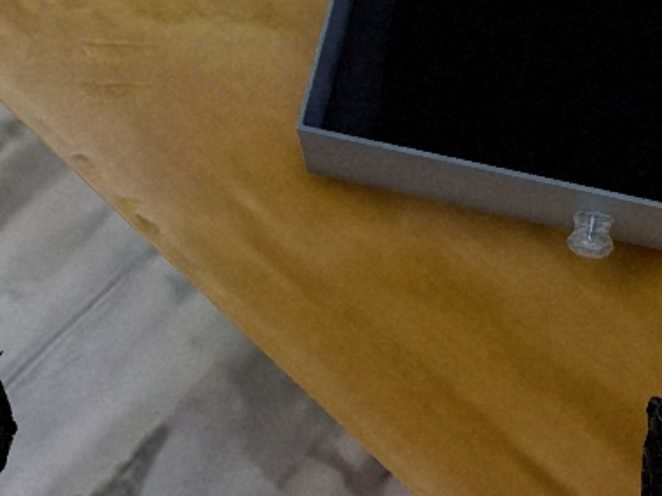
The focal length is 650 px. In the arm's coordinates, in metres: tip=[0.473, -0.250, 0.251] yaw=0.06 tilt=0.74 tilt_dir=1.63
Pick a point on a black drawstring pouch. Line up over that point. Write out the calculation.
Black drawstring pouch: at (528, 58)
Going straight down, the gripper lands at: (334, 412)
Offset right in the image ≈ 0.072 m
Offset up in the image ≈ 0.137 m
Image right, in the arm's axes = (cos(yaw), sin(yaw)) = (cos(0.06), sin(0.06)) = (0.998, 0.060)
Image up, in the arm's axes = (-sin(yaw), cos(yaw)) = (-0.060, 0.998)
Move = offset right * image right + offset up * image up = 0.072 * (0.998, 0.060) + 0.137 * (-0.060, 0.998) = (0.064, 0.141) m
Goal = tip + move = (0.473, -0.250) + (0.064, 0.141) = (0.537, -0.109) m
Distance to move = sqrt(0.064^2 + 0.141^2) = 0.155 m
Lined up before the move (within 0.02 m)? 0.155 >= 0.02, so no
